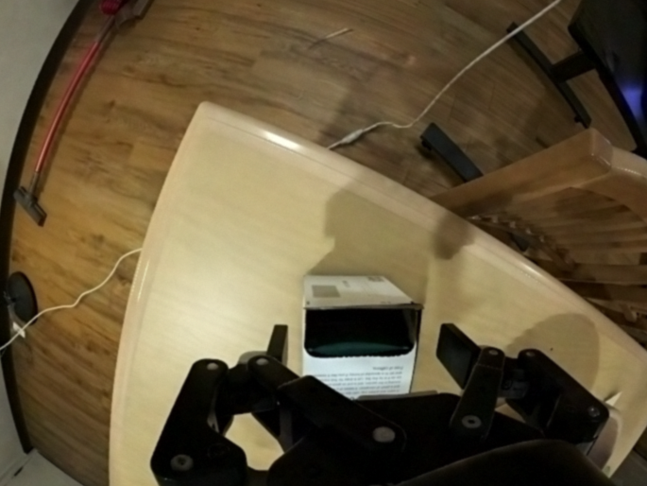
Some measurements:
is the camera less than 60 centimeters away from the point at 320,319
yes
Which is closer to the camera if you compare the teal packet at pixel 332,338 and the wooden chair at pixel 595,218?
the teal packet
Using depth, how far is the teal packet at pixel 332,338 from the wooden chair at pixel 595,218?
approximately 40.9 centimeters
